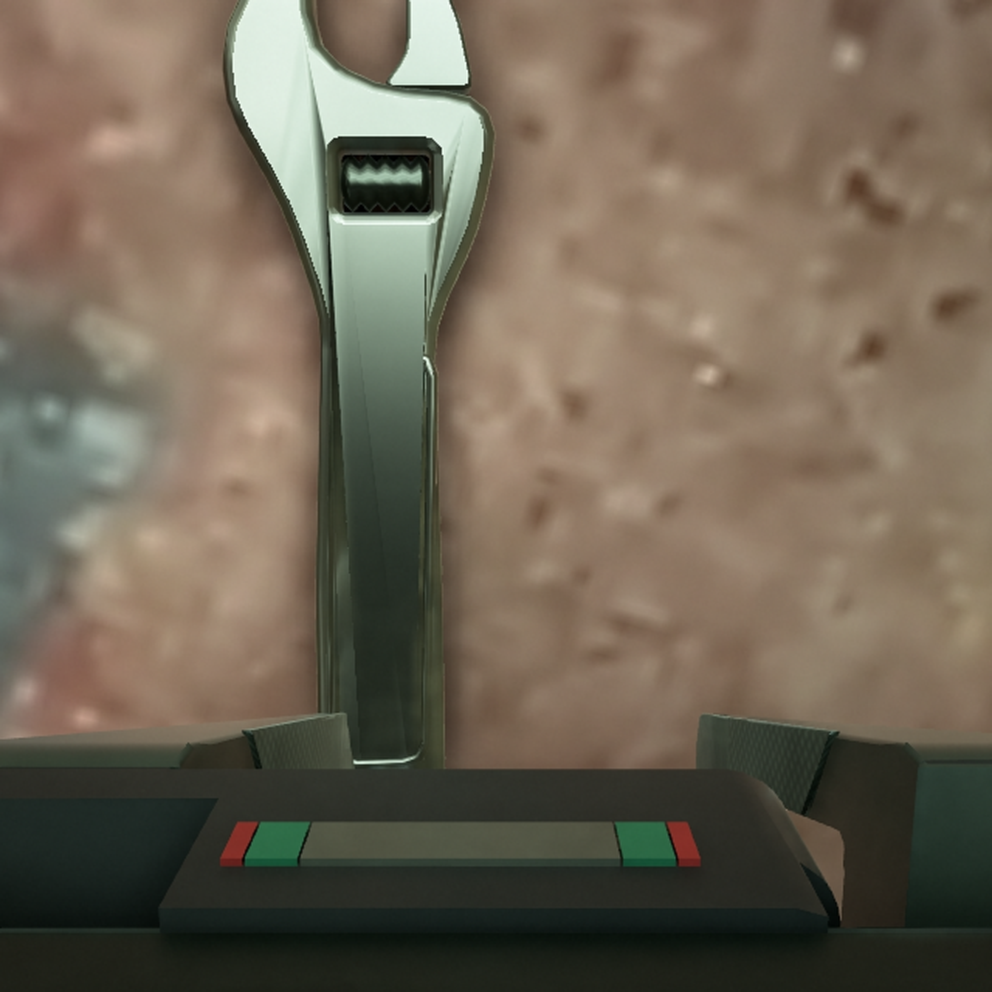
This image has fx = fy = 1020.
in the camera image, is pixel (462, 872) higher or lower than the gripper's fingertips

Lower.

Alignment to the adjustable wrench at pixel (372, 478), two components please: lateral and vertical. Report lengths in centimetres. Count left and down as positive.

+2.5, -4.2

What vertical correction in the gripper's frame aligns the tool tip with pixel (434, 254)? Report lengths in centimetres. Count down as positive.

-7.9

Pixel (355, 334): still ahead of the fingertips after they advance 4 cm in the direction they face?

No.

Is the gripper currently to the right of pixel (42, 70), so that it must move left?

Yes.

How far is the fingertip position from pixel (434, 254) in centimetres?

8.2

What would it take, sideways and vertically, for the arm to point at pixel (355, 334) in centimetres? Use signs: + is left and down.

+2.7, -6.6

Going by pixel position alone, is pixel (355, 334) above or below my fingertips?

Above.

